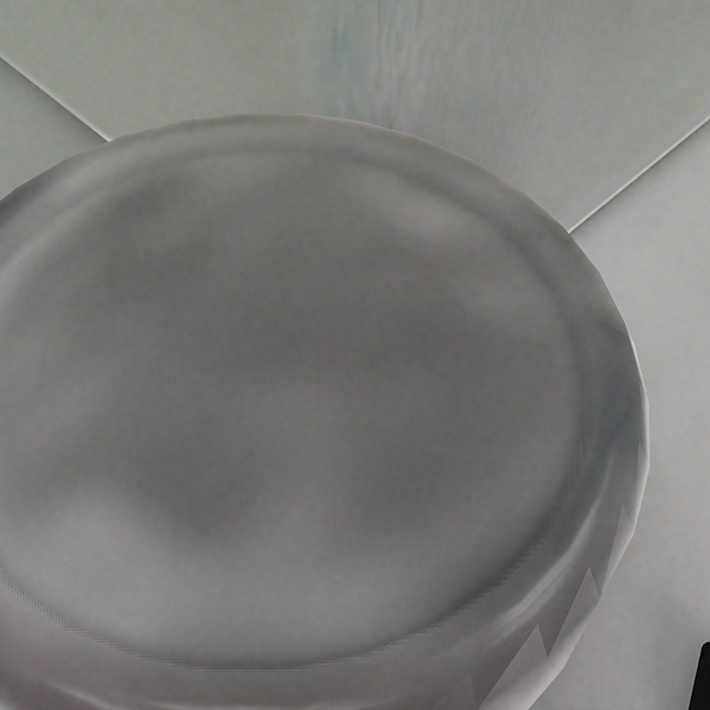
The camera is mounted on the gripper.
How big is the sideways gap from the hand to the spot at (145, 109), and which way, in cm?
3 cm to the left.

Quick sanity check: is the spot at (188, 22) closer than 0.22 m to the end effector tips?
Yes.

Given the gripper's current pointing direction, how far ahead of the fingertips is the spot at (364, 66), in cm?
4 cm.

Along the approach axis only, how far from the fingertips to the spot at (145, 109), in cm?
9 cm.

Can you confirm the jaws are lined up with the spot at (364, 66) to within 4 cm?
No.

